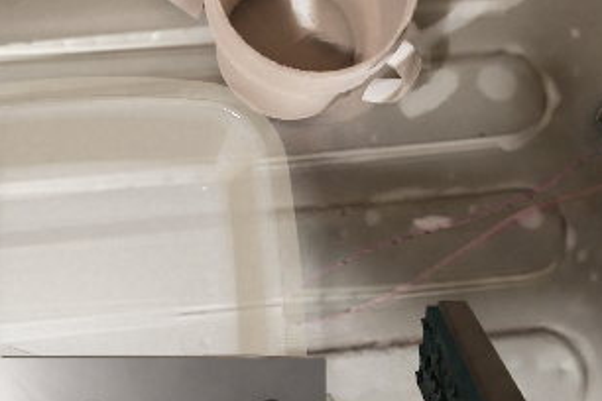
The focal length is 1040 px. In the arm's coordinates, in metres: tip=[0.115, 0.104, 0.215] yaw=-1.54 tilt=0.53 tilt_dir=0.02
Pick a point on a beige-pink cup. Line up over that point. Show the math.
Beige-pink cup: pixel (296, 32)
Spot straight below the gripper: (177, 355)
Gap right in the image ≈ 0.055 m
Gap up in the image ≈ 0.147 m
Image right, in the arm's axes = (cos(yaw), sin(yaw)) = (cos(-1.54), sin(-1.54)) = (0.031, -1.000)
Image up, in the arm's axes = (-sin(yaw), cos(yaw)) = (1.000, 0.031)
Move = gap right × image right + gap up × image up = 0.055 × (0.031, -1.000) + 0.147 × (1.000, 0.031) = (0.149, -0.050) m
Target = tip + move = (0.115, 0.104) + (0.149, -0.050) = (0.264, 0.054) m
Length of the move = √(0.149² + (-0.050)²) = 0.157 m
Lined up before moving (within 0.02 m)? 0.157 ≥ 0.02, so no
